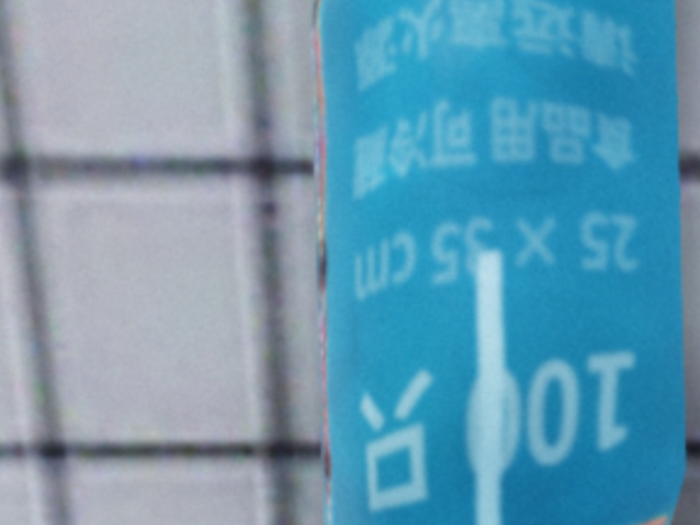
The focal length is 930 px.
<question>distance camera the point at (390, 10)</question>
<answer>11 cm</answer>
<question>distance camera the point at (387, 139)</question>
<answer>11 cm</answer>
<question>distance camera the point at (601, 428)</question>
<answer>12 cm</answer>
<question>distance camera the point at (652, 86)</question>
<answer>12 cm</answer>
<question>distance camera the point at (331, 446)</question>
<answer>13 cm</answer>
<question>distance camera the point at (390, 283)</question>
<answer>11 cm</answer>
